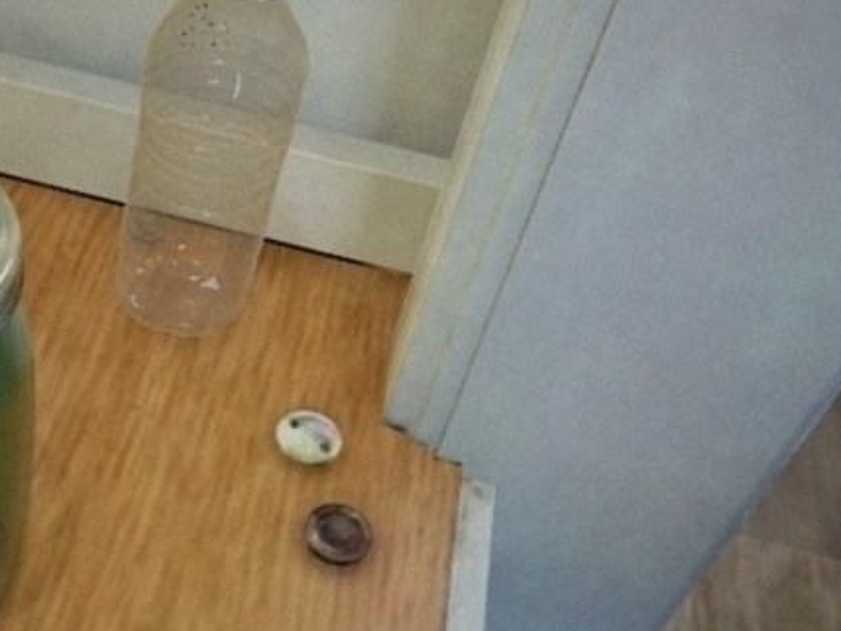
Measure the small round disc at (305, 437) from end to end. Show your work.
True size ≈ 2.8 cm
Edge pixels: (279, 424), (337, 454)
Size in pixels = √((337 - 279)² + (454 - 424)²) = 65 px
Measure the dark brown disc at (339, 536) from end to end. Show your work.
True size ≈ 2.8 cm
Edge pixels: (314, 511), (363, 560)
Size in pixels = √((363 - 314)² + (560 - 511)²) = 69 px
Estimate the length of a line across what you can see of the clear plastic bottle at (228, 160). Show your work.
True size ≈ 5.7 cm
Edge pixels: (136, 142), (280, 170)
Size in pixels = √((280 - 136)² + (170 - 142)²) = 147 px
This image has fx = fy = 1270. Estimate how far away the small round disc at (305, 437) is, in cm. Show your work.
Distance = focal length × true size / size in pixels = 1270 × 2.8 / 65 = 54.7 cm
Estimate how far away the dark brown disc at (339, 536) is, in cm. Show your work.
Distance = focal length × true size / size in pixels = 1270 × 2.8 / 69 = 51.5 cm
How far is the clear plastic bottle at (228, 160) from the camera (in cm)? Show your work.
Distance = focal length × true size / size in pixels = 1270 × 5.7 / 147 = 49.2 cm
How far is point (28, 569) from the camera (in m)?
0.470
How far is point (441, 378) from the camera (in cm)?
51.6
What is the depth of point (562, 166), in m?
0.430
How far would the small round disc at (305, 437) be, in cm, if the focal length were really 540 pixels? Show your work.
Distance = focal length × true size / size in pixels = 540 × 2.8 / 65 = 23.3 cm
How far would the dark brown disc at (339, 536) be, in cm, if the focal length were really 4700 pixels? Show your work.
Distance = focal length × true size / size in pixels = 4700 × 2.8 / 69 = 190.7 cm
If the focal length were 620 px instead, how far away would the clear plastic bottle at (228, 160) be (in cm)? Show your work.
Distance = focal length × true size / size in pixels = 620 × 5.7 / 147 = 24.0 cm
